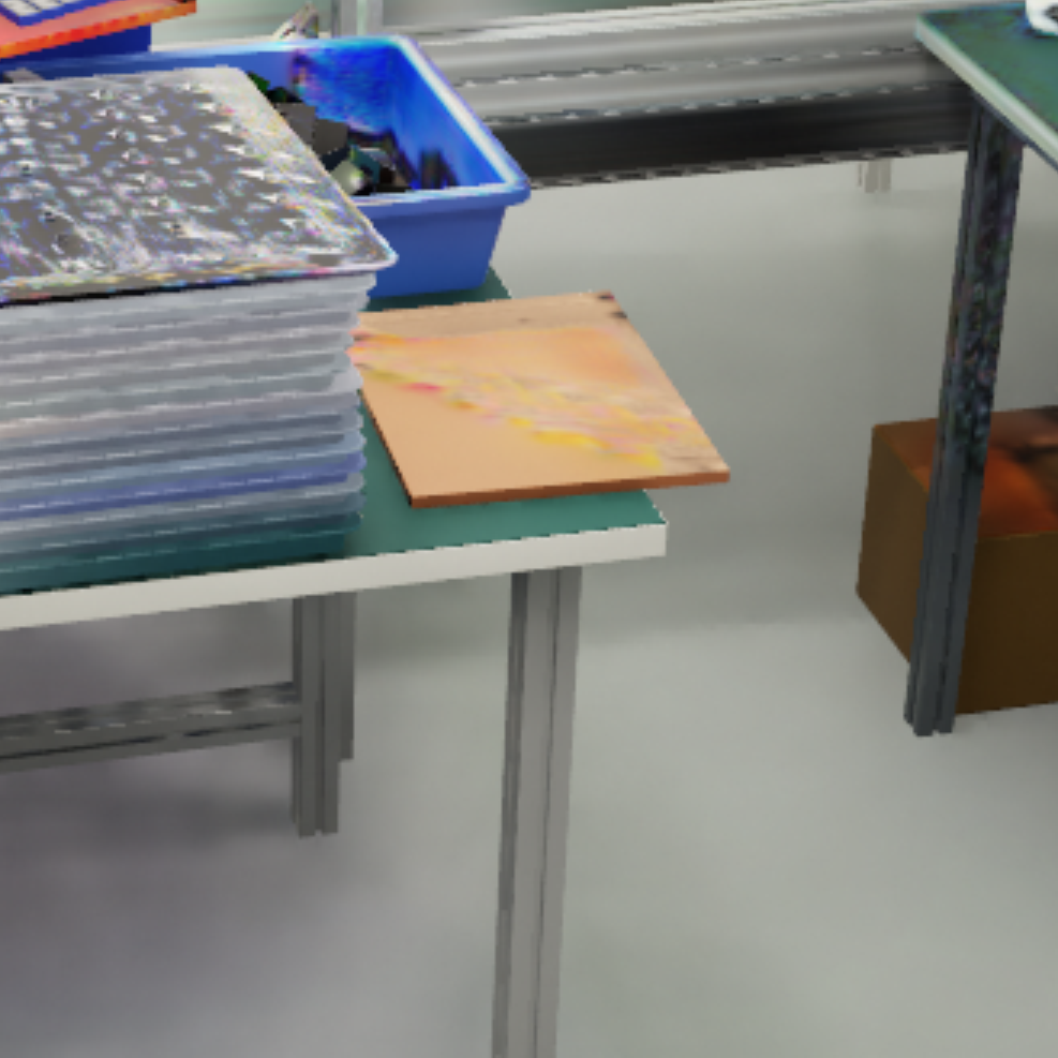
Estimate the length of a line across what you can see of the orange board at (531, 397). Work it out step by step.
True span ~ 23.0 cm
Endpoints: (366, 412), (674, 385)
Span in the image = sqrt((674 - 366)**2 + (412 - 385)**2) = 309 px
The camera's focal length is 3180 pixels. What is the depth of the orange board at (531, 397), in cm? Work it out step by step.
Distance = focal length * true span / span in the image = 3180 * 23.0 / 309 = 236.7 cm
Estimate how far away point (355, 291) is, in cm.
199.8
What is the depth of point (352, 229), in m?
2.03
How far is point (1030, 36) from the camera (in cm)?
300.0
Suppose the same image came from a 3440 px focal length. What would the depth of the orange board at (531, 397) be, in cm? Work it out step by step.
Distance = focal length * true span / span in the image = 3440 * 23.0 / 309 = 256.1 cm
